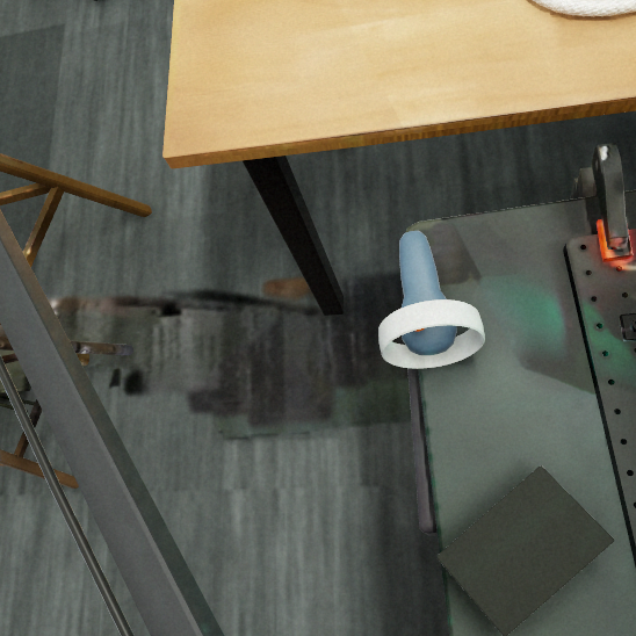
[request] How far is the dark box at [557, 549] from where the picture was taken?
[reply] That's 0.513 m.
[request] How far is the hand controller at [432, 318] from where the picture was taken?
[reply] That's 0.551 m.
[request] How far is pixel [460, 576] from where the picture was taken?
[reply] That's 0.518 m.
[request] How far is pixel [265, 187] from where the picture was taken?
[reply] That's 0.928 m.
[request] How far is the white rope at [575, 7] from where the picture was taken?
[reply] That's 0.709 m.
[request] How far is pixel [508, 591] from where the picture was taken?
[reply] That's 0.509 m.
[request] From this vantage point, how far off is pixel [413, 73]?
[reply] Roughly 0.735 m from the viewpoint.
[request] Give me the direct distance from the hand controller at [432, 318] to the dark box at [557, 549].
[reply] About 0.199 m apart.
